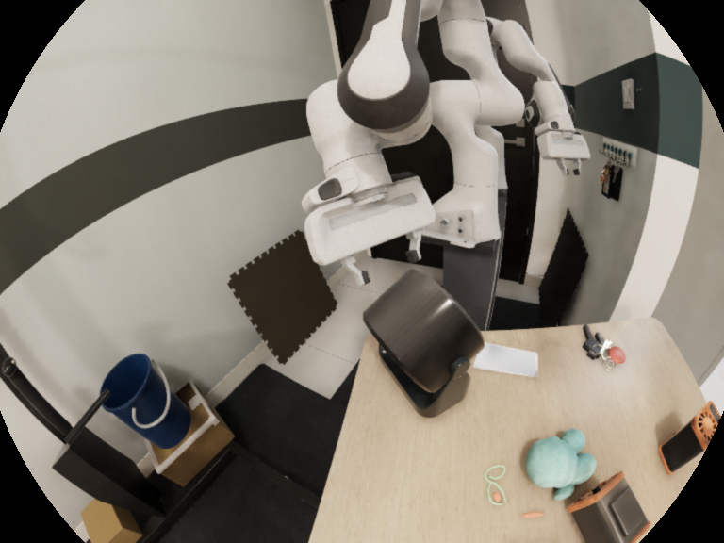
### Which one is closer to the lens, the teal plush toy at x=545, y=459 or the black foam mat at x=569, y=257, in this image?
The teal plush toy

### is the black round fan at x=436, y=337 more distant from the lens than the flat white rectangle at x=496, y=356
No

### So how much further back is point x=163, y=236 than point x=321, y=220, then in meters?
Approx. 0.560 m

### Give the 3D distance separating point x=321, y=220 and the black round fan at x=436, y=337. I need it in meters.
Approx. 0.198 m

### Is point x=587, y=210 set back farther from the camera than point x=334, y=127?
Yes

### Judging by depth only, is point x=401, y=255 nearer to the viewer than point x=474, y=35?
No

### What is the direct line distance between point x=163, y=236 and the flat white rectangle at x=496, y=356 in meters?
Approx. 1.198 m

